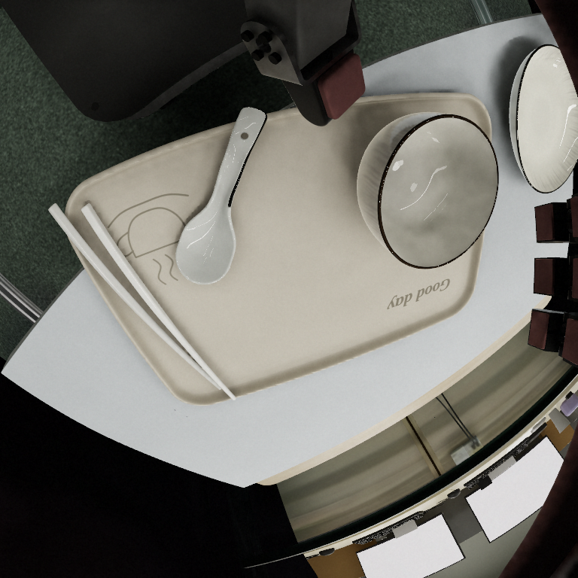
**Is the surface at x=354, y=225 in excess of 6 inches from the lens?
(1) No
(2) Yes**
(2) Yes

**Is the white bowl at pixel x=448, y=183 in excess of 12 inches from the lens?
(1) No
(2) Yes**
(1) No

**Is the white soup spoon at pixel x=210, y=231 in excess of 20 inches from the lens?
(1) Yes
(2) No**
(2) No

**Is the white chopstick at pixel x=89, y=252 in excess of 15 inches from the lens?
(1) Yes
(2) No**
(2) No

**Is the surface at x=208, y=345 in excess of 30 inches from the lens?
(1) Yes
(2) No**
(2) No

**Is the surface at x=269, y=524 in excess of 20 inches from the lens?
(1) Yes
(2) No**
(1) Yes

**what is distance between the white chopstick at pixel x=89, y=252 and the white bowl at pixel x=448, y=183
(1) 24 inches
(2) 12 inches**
(2) 12 inches

